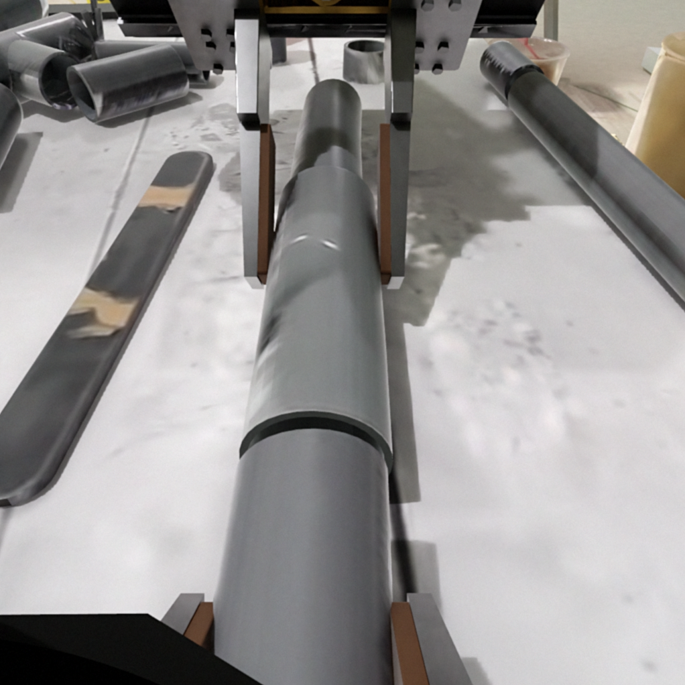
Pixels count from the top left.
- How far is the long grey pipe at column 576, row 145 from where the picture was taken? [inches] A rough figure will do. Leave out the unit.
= 10
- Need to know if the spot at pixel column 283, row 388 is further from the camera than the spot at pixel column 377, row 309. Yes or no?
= no
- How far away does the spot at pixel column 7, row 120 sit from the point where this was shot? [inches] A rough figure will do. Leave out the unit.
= 10
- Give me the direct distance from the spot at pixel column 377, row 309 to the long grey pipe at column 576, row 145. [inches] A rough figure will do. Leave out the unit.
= 6
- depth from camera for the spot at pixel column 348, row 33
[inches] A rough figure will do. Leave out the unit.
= 8
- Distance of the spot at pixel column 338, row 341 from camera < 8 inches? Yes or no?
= yes
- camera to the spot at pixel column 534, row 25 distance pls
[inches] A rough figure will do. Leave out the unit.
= 8
